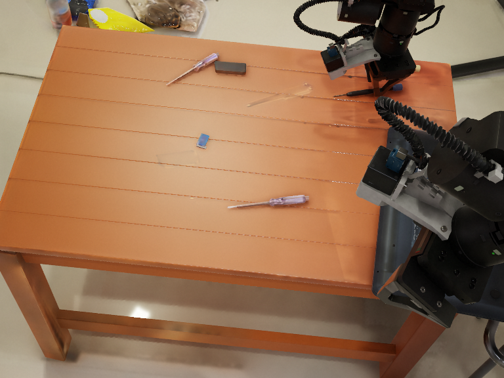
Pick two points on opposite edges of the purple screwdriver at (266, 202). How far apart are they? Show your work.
True span ≈ 13.1 cm
Edge pixels: (227, 207), (309, 198)
Span in pixels = √((309 - 227)² + (207 - 198)²) = 82 px
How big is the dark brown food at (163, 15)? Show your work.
True span ≈ 9.6 cm
Edge pixels: (145, 15), (179, 15)
Span in pixels = 179 - 145 = 34 px
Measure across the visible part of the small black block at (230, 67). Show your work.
True span ≈ 5.7 cm
Edge pixels: (214, 66), (245, 69)
Span in pixels = √((245 - 214)² + (69 - 66)²) = 31 px
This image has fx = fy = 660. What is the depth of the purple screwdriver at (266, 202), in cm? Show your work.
Distance = focal length · true span / span in pixels = 660 · 13.1 / 82 = 105.4 cm
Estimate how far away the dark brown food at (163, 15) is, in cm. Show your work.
Distance = focal length · true span / span in pixels = 660 · 9.6 / 34 = 186.4 cm
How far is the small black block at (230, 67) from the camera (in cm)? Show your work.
Distance = focal length · true span / span in pixels = 660 · 5.7 / 31 = 121.4 cm
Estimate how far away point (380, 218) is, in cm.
103.1
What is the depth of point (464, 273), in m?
0.569
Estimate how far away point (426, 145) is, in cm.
110.4
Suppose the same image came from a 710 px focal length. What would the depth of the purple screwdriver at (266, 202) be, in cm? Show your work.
Distance = focal length · true span / span in pixels = 710 · 13.1 / 82 = 113.4 cm
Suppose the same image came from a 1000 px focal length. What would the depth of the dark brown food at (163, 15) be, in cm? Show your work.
Distance = focal length · true span / span in pixels = 1000 · 9.6 / 34 = 282.4 cm
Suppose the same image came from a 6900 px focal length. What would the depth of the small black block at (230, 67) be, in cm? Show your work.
Distance = focal length · true span / span in pixels = 6900 · 5.7 / 31 = 1268.7 cm
